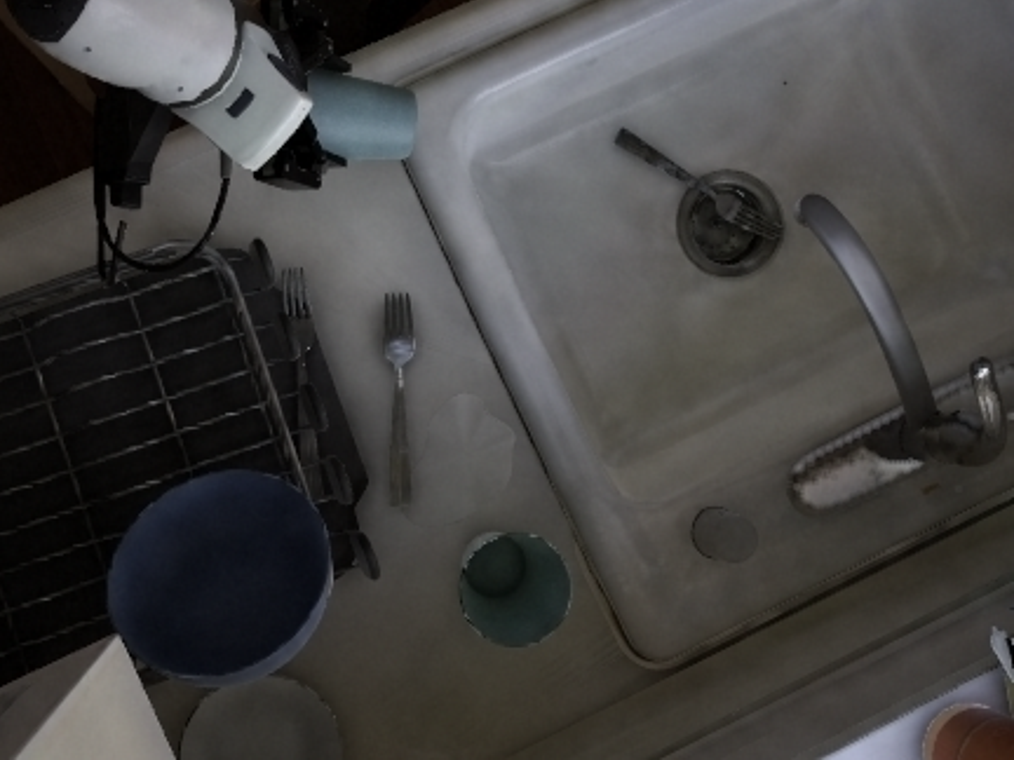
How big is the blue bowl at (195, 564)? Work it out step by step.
Physical span: about 17.2 cm
Edge pixels: (107, 578), (330, 578)
Span in pixels = 330 - 107 = 223 px
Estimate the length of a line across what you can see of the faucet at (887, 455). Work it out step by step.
Physical span: about 6.0 cm
Edge pixels: (870, 420), (900, 483)
Span in pixels = sqrt((900 - 870)^2 + (483 - 420)^2) = 70 px
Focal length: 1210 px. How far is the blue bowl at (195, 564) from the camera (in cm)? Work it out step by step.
Distance = focal length * physical span / span in pixels = 1210 * 17.2 / 223 = 93.3 cm
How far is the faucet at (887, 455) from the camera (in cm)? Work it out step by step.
Distance = focal length * physical span / span in pixels = 1210 * 6.0 / 70 = 103.7 cm
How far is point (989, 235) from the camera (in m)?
1.273
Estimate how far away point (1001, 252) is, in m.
1.269
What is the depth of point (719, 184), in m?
1.299
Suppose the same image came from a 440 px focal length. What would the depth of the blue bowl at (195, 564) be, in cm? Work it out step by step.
Distance = focal length * physical span / span in pixels = 440 * 17.2 / 223 = 33.9 cm
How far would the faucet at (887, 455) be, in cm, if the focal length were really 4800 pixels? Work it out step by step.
Distance = focal length * physical span / span in pixels = 4800 * 6.0 / 70 = 411.4 cm
